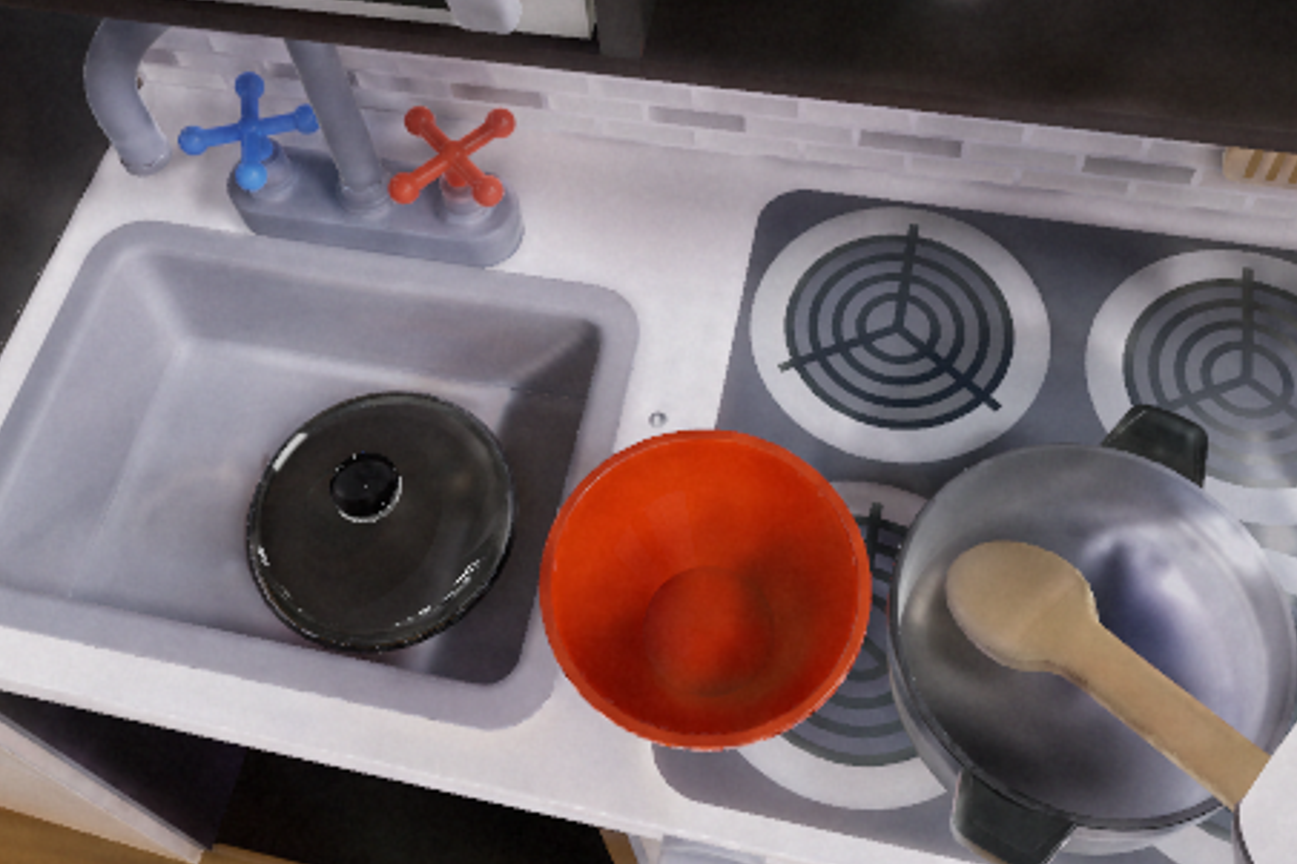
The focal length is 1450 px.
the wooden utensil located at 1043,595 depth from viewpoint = 48.8 cm
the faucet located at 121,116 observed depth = 51.8 cm
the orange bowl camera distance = 53.0 cm
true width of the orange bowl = 10.8 cm
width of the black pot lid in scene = 11.6 cm
